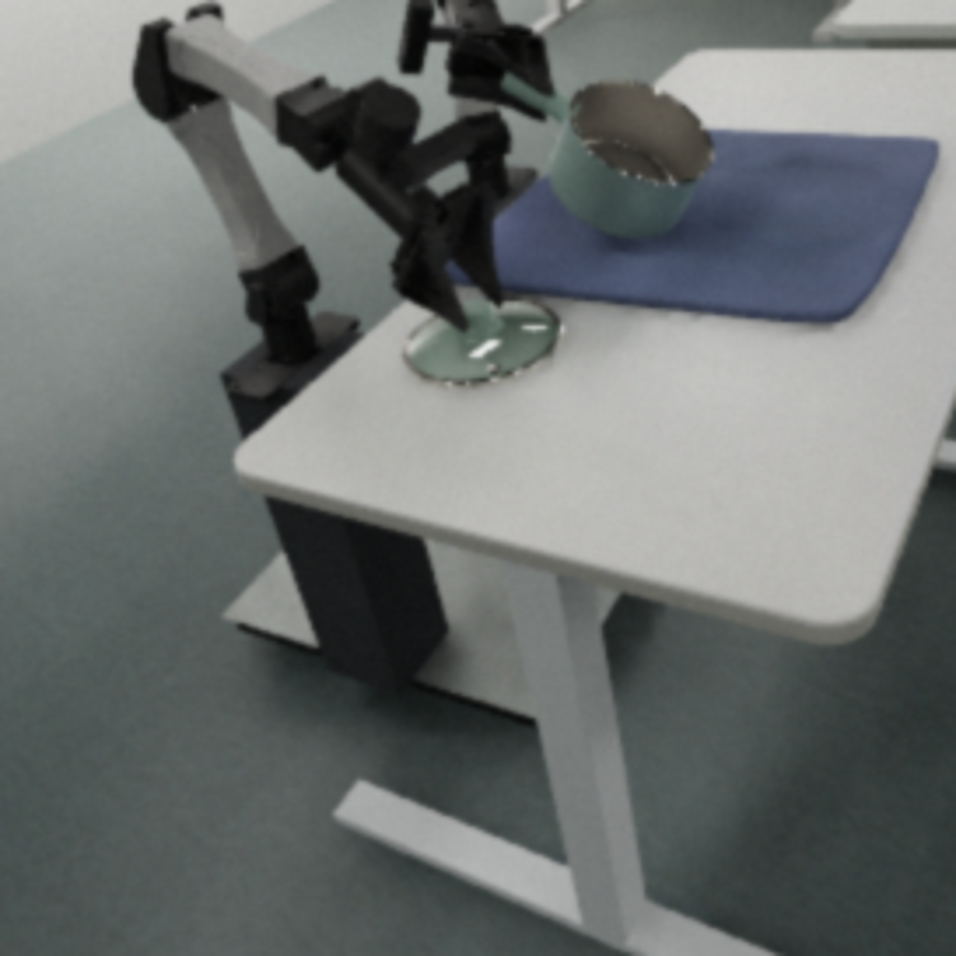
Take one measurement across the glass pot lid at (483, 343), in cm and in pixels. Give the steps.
Real size: about 16.9 cm
Endpoints: (402, 343), (560, 343)
Apparent size = 560 - 402 = 158 px
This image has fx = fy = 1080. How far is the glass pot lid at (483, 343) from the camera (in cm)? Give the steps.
Depth = focal length * real size / apparent size = 1080 * 16.9 / 158 = 115.5 cm
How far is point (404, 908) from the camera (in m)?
1.423
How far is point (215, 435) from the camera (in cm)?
246.7
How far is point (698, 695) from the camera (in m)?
1.637
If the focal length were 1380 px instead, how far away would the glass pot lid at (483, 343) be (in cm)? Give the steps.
Depth = focal length * real size / apparent size = 1380 * 16.9 / 158 = 147.6 cm
